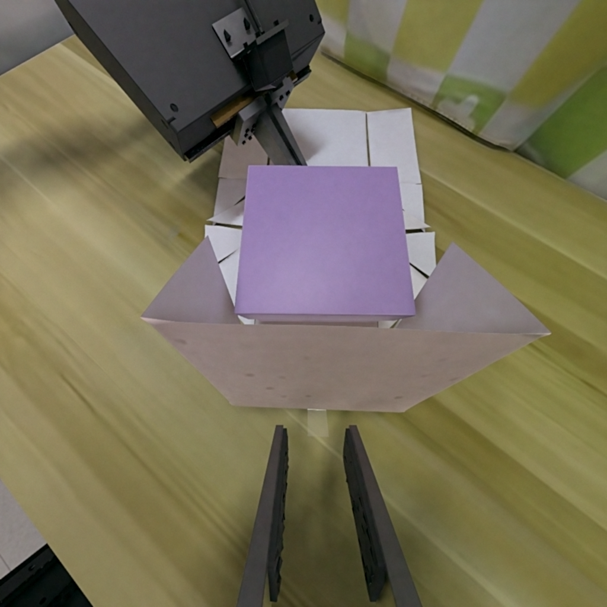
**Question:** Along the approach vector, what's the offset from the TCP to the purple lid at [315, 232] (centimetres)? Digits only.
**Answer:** 6.5

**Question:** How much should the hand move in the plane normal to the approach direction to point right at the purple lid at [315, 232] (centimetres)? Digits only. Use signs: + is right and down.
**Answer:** 0.1, -11.5

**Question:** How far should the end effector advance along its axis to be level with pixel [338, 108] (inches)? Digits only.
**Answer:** 9.5

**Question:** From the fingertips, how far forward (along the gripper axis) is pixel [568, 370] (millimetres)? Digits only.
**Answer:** 70

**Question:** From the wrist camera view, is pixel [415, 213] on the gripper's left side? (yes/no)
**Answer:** No

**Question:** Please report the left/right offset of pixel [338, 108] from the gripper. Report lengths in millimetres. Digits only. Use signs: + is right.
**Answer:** 41

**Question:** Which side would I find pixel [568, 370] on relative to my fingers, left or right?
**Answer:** right

